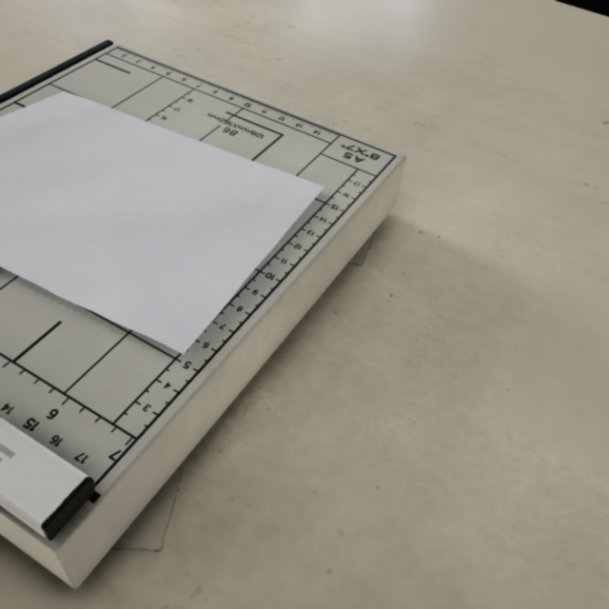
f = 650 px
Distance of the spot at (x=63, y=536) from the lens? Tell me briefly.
Somewhere near 17.2 centimeters.

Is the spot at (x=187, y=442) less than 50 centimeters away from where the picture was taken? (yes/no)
Yes.

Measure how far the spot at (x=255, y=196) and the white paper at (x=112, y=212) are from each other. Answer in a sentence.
The distance is about 5.8 centimeters.

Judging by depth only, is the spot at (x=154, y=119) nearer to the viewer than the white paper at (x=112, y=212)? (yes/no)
No.

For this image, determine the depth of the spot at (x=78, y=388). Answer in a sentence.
It's roughly 20.3 centimeters from the lens.

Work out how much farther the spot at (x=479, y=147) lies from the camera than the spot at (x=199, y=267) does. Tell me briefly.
Around 13.8 centimeters deeper.

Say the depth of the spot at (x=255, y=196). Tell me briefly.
Estimated at 26.8 centimeters.

